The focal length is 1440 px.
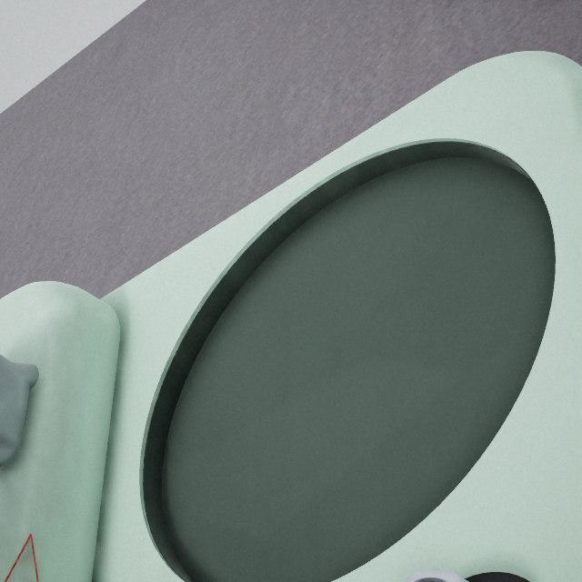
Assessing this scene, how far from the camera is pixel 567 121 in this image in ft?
1.36

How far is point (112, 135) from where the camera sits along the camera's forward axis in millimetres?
759

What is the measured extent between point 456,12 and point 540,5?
0.159 feet

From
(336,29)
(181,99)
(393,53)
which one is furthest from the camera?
(181,99)

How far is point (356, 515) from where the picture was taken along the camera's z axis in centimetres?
39.9

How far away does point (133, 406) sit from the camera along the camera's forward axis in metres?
0.49

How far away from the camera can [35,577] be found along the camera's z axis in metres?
0.43

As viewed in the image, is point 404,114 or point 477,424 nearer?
point 477,424

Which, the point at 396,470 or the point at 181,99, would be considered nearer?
the point at 396,470

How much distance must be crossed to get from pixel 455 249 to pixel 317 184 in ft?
0.23

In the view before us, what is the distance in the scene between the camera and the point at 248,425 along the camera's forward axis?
45.5 centimetres

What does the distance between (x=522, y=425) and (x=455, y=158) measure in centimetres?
12.5

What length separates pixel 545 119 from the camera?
0.42 m

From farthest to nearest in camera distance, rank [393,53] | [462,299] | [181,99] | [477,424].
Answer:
[181,99] > [393,53] > [462,299] > [477,424]

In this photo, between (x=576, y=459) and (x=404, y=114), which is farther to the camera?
(x=404, y=114)

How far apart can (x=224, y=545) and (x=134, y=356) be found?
9.8 cm

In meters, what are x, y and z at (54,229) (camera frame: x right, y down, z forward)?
(-0.123, -0.032, 0.743)

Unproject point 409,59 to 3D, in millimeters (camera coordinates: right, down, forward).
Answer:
(50, -97, 603)

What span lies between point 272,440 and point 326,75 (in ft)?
0.81

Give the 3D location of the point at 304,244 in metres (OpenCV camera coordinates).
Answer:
(0.005, -0.016, 0.491)

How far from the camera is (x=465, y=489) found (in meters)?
0.36

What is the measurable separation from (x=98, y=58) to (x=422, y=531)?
0.53m

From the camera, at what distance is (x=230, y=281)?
50.0 cm
